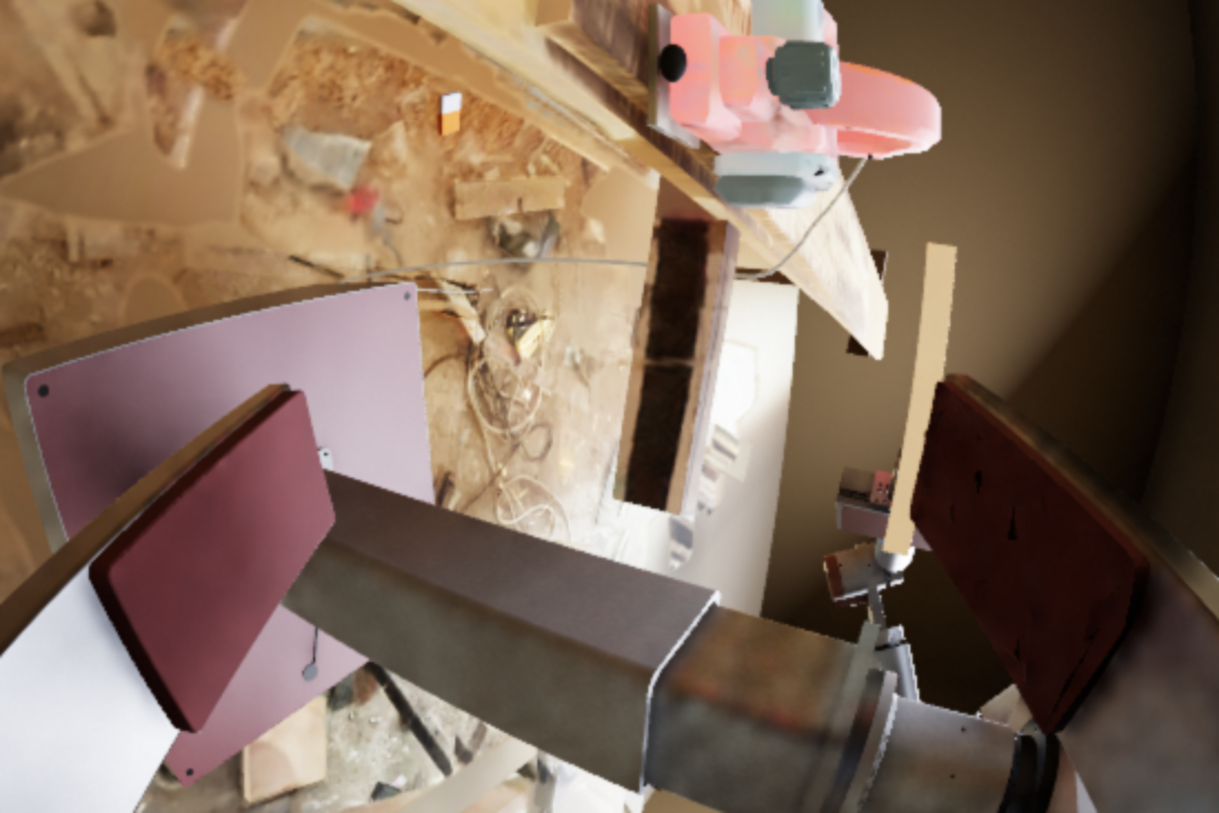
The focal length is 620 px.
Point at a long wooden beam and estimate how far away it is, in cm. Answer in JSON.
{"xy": [673, 356], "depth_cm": 54.2}
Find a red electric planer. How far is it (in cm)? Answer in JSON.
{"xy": [749, 107], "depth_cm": 28.8}
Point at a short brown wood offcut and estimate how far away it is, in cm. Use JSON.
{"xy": [482, 205], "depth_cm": 134.3}
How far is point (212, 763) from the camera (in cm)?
70.9
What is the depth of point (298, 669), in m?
0.833
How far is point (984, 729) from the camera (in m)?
0.366
